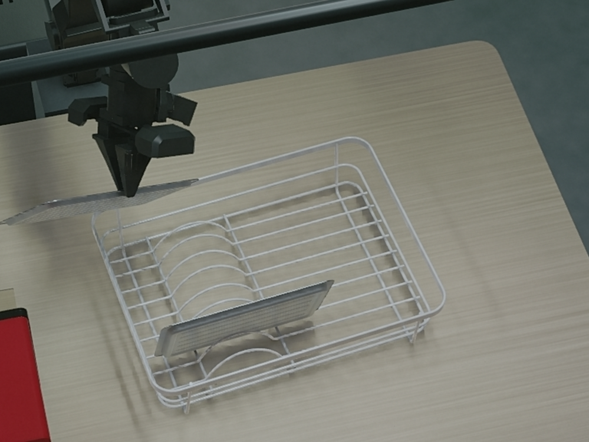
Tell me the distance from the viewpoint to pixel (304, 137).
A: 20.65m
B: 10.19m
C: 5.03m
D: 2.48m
D
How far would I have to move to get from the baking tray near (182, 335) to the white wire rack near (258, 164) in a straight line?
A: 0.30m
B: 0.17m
A
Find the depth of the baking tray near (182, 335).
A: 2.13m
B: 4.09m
A
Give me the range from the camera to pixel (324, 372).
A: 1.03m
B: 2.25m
B
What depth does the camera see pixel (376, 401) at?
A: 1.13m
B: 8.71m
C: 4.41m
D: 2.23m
D
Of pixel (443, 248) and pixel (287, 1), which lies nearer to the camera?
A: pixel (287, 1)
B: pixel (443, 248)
B
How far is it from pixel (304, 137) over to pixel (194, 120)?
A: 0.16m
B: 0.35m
A
